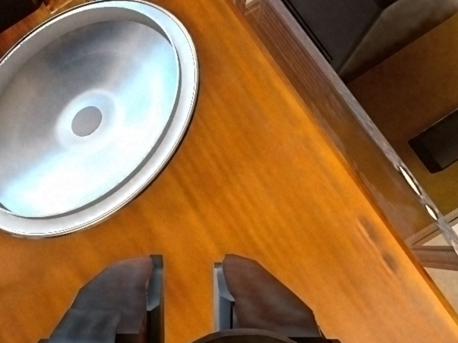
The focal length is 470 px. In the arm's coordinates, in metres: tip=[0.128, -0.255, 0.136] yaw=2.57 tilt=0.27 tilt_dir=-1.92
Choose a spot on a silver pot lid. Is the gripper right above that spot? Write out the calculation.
Silver pot lid: pixel (105, 136)
Spot straight below the gripper: (197, 282)
Gap right in the picture: about -0.033 m
Gap up in the picture: about 0.053 m
Picture right, in the arm's axes = (cos(yaw), sin(yaw)) = (cos(2.57), sin(2.57)) = (-0.841, 0.541)
Picture up, in the arm's axes = (-sin(yaw), cos(yaw)) = (-0.541, -0.841)
Move = gap right * picture right + gap up * picture up = -0.033 * (-0.841, 0.541) + 0.053 * (-0.541, -0.841) = (-0.001, -0.062) m
Goal = tip + move = (0.128, -0.255) + (-0.001, -0.062) = (0.127, -0.317) m
Distance to move = sqrt((-0.001)^2 + (-0.062)^2) = 0.062 m
Lined up (within 0.02 m)? 0.062 >= 0.02, so no
